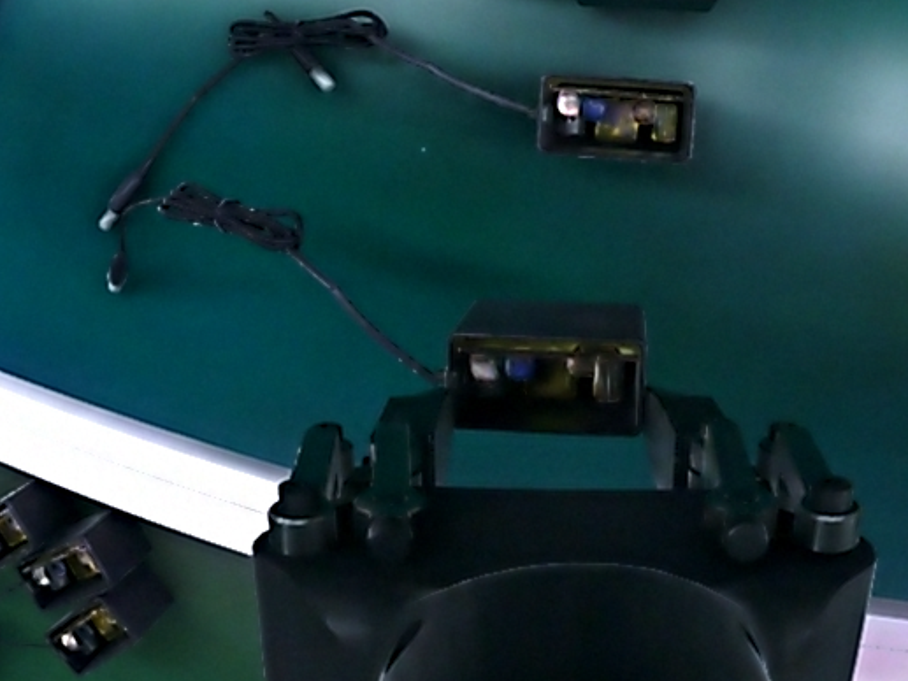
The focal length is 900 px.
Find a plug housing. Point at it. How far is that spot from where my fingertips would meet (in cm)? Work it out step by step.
Where the fingertips would meet: at (547, 395), depth: about 23.9 cm
Plug housing: at (554, 344), depth: about 22.7 cm
Ahead = object depth - fingertip depth = 22.7 - 23.9 = -1.2 cm
Right of the fingertips: about 0.1 cm
Down from the fingertips: about -1.5 cm
Straight-line distance = sqrt(ahead^2 + right^2 + down^2) = sqrt((-1.2)^2 + 0.1^2 + (-1.5)^2) = 1.9 cm
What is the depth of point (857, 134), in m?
0.31
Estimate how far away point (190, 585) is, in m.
0.37
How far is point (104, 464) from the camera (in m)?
0.35
